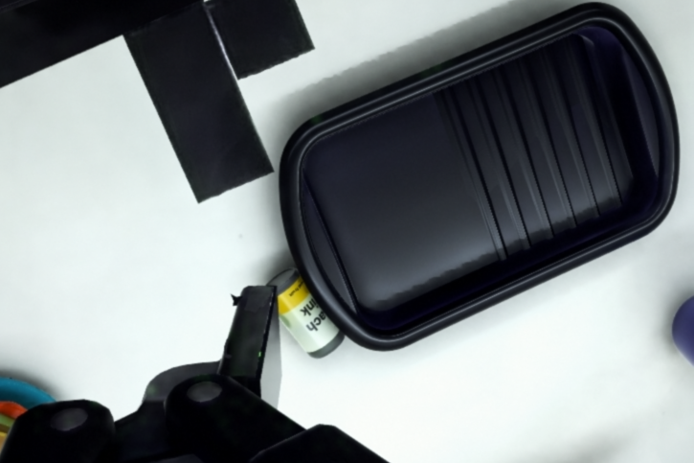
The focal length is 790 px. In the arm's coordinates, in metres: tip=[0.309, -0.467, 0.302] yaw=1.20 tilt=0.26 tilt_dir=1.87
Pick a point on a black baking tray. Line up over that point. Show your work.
Black baking tray: at (555, 165)
Going straight down, the gripper lands at: (286, 160)
Offset right in the image ≈ 0.180 m
Offset up in the image ≈ -0.014 m
Image right, in the arm's axes = (cos(yaw), sin(yaw)) = (cos(1.20), sin(1.20)) = (0.362, 0.932)
Image up, in the arm's axes = (-sin(yaw), cos(yaw)) = (-0.932, 0.362)
Move = offset right · image right + offset up · image up = 0.180 · (0.362, 0.932) + (-0.014) · (-0.932, 0.362) = (0.078, 0.163) m
New position = tip + move = (0.309, -0.467) + (0.078, 0.163) = (0.387, -0.304) m
Length of the move = √(0.078² + 0.163²) = 0.181 m
Lined up to begin with (within 0.02 m)? 0.181 ≥ 0.02, so no
